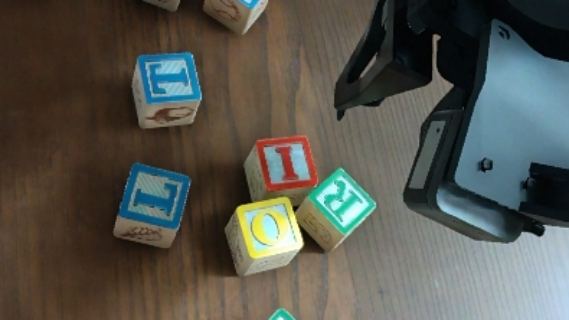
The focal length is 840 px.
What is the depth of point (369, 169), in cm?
50.8
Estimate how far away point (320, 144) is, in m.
0.503
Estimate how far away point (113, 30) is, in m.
0.487
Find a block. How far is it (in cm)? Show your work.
Position in the image: (270, 241)
Endpoints: (229, 245), (297, 225)
Apparent size = sqrt((297 - 229)**2 + (245 - 225)**2) = 71 px
Physical size ~ 4.0 cm
Distance from the camera = focal length * physical size / apparent size = 840 * 4.0 / 71 = 47.3 cm
